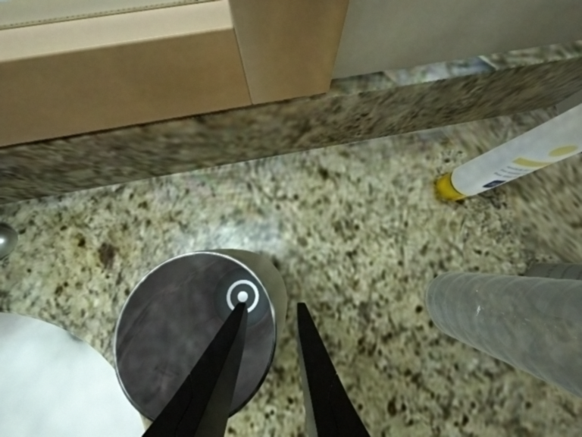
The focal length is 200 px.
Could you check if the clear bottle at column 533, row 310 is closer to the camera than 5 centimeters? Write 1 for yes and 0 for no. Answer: 0
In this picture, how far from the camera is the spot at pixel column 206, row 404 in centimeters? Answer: roughly 6.2 centimeters
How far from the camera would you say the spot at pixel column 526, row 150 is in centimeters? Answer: roughly 13.9 centimeters
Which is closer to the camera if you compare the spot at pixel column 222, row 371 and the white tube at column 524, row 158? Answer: the spot at pixel column 222, row 371
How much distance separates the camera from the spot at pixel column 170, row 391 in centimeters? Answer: roughly 10.6 centimeters
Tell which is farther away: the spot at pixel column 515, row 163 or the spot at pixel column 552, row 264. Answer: the spot at pixel column 552, row 264
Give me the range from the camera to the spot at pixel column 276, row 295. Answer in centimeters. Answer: roughly 11.5 centimeters
